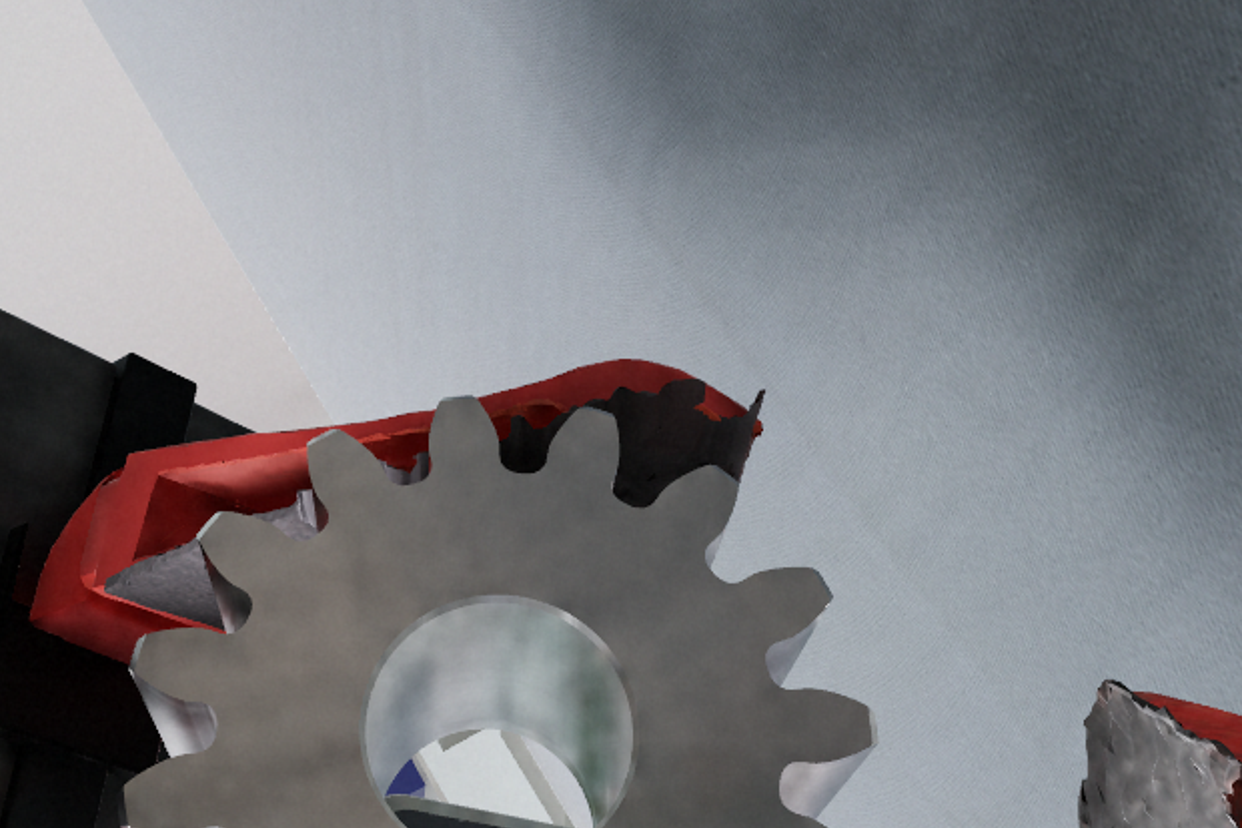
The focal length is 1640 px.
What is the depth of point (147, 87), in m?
0.921
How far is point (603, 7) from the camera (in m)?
0.343
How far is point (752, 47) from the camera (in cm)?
29.5
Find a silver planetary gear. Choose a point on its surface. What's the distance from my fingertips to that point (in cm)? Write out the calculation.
Where the fingertips would meet: at (542, 796), depth: about 9.3 cm
Silver planetary gear: at (712, 780), depth: about 9.0 cm
Forward = object depth - fingertip depth = 9.0 - 9.3 = -0.3 cm
Right of the fingertips: about 0.9 cm
Down from the fingertips: about -0.2 cm
Straight-line distance = sqrt(forward^2 + right^2 + down^2) = sqrt((-0.3)^2 + 0.9^2 + (-0.2)^2) = 1.0 cm
